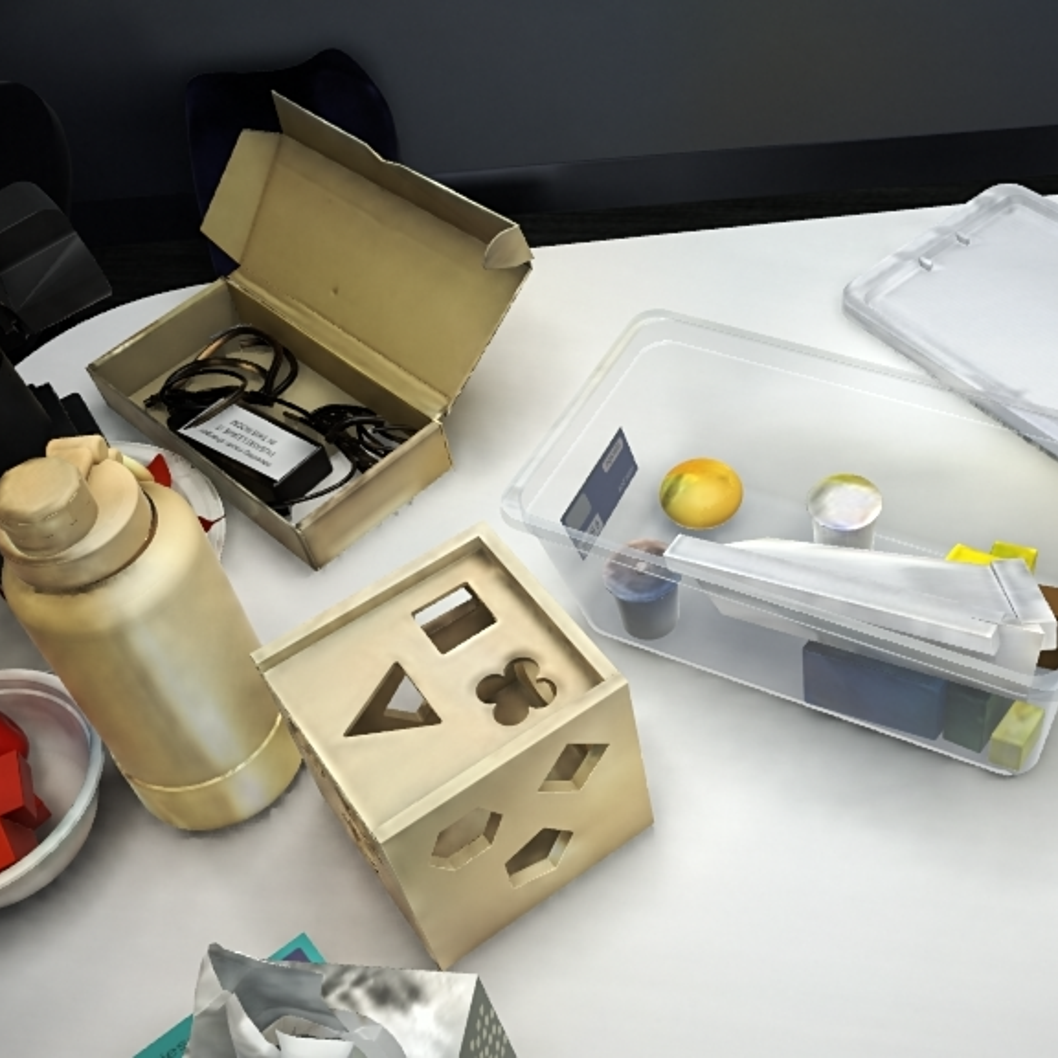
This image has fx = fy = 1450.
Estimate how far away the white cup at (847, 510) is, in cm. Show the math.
True span ≈ 4.3 cm
Edges: (806, 506), (877, 514)
Apparent span = sqrt((877 - 806)^2 + (514 - 506)^2) = 71 px
Depth = focal length * true span / apparent span = 1450 * 4.3 / 71 = 87.8 cm
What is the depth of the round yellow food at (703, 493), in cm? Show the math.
True span ≈ 5.4 cm
Edges: (659, 493), (743, 493)
Apparent span = 743 - 659 = 84 px
Depth = focal length * true span / apparent span = 1450 * 5.4 / 84 = 93.2 cm
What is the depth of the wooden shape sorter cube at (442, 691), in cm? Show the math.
True span ≈ 19.2 cm
Edges: (370, 584), (571, 880)
Apparent span = sqrt((571 - 370)^2 + (880 - 584)^2) = 358 px
Depth = focal length * true span / apparent span = 1450 * 19.2 / 358 = 77.8 cm
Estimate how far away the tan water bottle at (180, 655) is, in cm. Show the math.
True span ≈ 9.4 cm
Edges: (84, 713), (247, 616)
Apparent span = sqrt((247 - 84)^2 + (713 - 616)^2) = 190 px
Depth = focal length * true span / apparent span = 1450 * 9.4 / 190 = 71.7 cm
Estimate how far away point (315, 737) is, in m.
0.709
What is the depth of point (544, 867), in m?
0.769
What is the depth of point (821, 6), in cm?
221.3
